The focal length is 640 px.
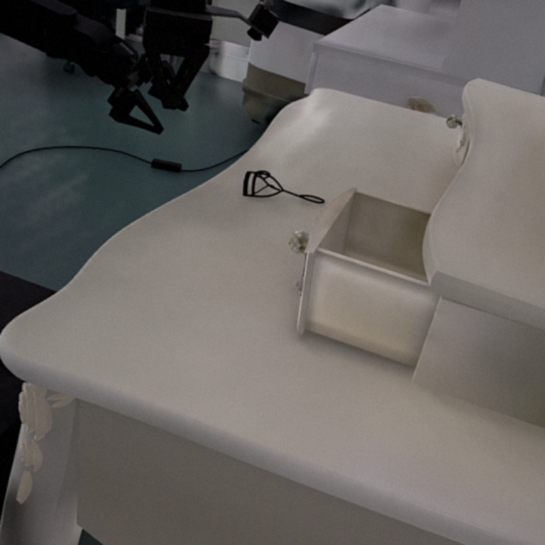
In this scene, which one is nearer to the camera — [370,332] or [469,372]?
[469,372]

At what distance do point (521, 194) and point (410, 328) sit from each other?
22.2 centimetres

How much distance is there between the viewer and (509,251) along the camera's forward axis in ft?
1.72

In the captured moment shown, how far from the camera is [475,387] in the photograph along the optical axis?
50.1 cm

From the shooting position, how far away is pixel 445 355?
49.7 centimetres

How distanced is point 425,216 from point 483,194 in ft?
0.20

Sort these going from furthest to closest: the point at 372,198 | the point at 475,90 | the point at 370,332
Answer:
the point at 475,90
the point at 372,198
the point at 370,332

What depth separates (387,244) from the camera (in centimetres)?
65.1

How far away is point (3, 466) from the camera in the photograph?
3.538 ft

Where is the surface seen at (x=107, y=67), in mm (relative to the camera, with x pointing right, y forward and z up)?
(-274, 1067, 341)

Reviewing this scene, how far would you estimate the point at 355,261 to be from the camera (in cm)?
50.6

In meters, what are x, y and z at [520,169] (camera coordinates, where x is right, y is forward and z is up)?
(0.271, 0.703, 0.112)

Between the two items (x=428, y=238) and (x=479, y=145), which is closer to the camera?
(x=428, y=238)

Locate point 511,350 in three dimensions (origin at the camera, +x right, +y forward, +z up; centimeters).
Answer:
(17.7, 47.7, -5.8)

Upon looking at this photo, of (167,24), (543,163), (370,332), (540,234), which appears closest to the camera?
(370,332)

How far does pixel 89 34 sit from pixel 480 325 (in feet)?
2.77

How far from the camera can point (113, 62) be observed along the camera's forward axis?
3.493 ft

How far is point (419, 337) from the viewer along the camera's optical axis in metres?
0.52

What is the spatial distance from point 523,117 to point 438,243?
1.682 ft

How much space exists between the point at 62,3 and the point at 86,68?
0.384 ft

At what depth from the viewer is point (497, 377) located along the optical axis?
1.610 feet

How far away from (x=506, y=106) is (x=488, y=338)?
0.59m

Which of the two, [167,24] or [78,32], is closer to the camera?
[167,24]
